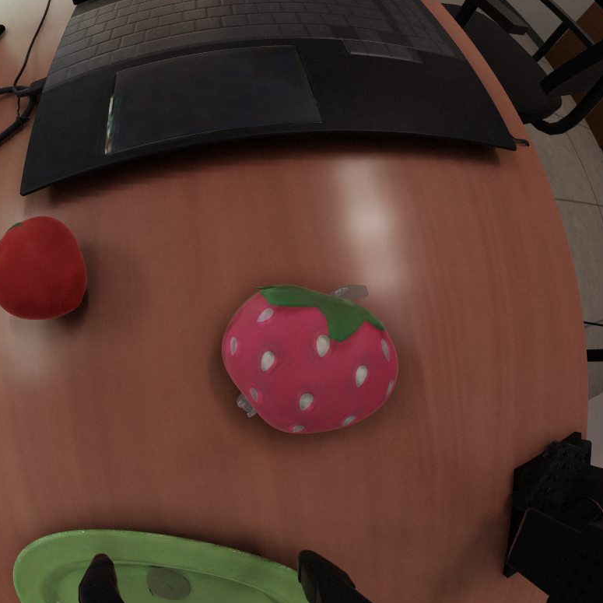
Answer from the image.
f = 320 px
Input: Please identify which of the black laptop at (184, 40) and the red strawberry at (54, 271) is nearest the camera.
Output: The red strawberry.
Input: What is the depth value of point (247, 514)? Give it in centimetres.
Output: 14 centimetres.
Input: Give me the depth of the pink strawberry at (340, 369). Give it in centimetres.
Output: 12 centimetres.
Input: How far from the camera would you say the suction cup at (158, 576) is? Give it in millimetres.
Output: 121 millimetres.
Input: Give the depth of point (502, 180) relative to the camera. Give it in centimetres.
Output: 20 centimetres.
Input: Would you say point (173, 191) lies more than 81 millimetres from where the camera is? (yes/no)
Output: Yes.
